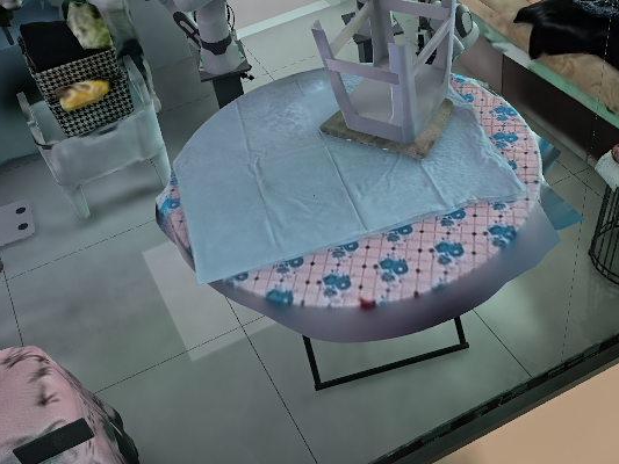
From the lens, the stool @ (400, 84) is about 2.29 m away.
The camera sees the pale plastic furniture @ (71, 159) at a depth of 3.42 m.
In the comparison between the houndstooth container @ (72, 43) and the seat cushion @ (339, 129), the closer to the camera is the seat cushion.
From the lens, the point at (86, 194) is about 3.80 m away.
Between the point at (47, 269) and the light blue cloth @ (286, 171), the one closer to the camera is the light blue cloth @ (286, 171).
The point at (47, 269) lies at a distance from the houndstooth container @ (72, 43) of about 0.98 m.
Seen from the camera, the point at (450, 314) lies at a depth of 2.21 m.
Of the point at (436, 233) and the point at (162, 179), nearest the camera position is the point at (436, 233).
